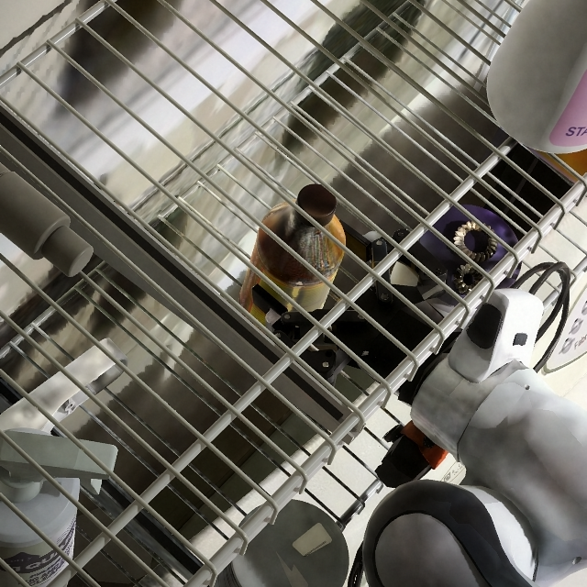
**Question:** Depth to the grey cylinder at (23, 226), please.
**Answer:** 90 cm.

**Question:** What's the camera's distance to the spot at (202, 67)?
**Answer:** 131 cm.

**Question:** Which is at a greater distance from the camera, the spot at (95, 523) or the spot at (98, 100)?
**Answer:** The spot at (98, 100).

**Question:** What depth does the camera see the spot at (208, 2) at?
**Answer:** 122 cm.

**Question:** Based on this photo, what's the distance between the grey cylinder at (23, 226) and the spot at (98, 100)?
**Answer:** 30 cm.

